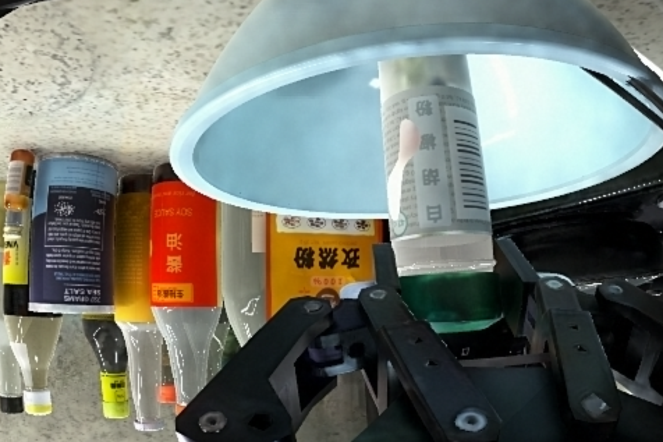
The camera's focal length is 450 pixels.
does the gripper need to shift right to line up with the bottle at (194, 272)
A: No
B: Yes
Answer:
A
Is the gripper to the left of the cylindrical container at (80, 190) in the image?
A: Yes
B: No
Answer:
B
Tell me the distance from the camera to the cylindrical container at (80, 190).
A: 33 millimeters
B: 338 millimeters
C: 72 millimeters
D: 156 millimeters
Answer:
B
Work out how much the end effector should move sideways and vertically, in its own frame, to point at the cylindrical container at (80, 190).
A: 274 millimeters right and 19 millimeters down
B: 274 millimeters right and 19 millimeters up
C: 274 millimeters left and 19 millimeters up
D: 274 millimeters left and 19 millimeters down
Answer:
D
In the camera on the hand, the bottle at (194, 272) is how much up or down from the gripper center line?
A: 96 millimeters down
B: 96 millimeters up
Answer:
A
